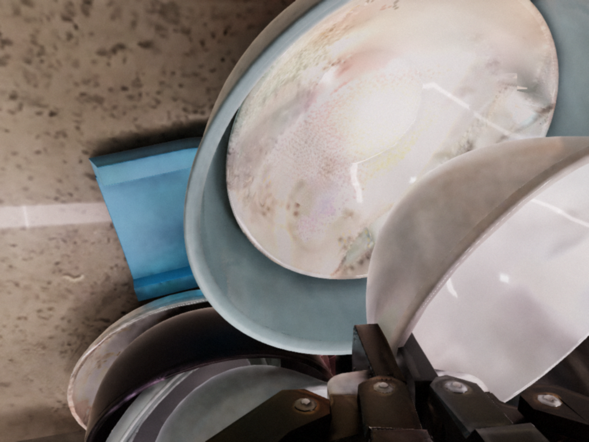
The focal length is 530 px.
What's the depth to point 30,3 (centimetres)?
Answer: 23.1
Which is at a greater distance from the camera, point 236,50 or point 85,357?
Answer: point 85,357
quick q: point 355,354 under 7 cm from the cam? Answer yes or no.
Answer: no
